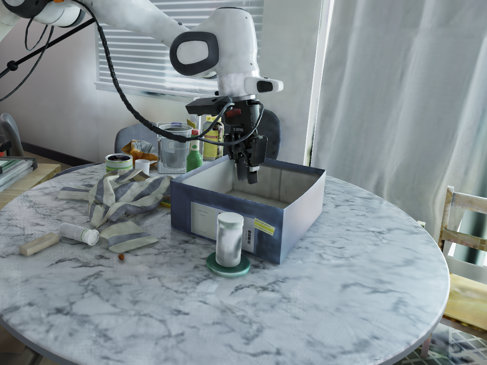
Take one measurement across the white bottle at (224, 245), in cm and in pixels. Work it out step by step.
Actual size ≈ 4.7 cm
Edges: (216, 245), (241, 247)
Size in pixels = √((241 − 216)² + (247 − 245)²) = 25 px
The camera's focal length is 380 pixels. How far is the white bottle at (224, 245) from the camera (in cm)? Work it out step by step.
Distance from the camera = focal length × actual size / size in pixels = 380 × 4.7 / 25 = 71.4 cm
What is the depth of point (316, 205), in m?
0.928
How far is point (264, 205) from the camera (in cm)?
73.9
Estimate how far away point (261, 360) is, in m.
0.519
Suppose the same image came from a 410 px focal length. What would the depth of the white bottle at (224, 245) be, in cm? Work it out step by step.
Distance from the camera = focal length × actual size / size in pixels = 410 × 4.7 / 25 = 77.1 cm
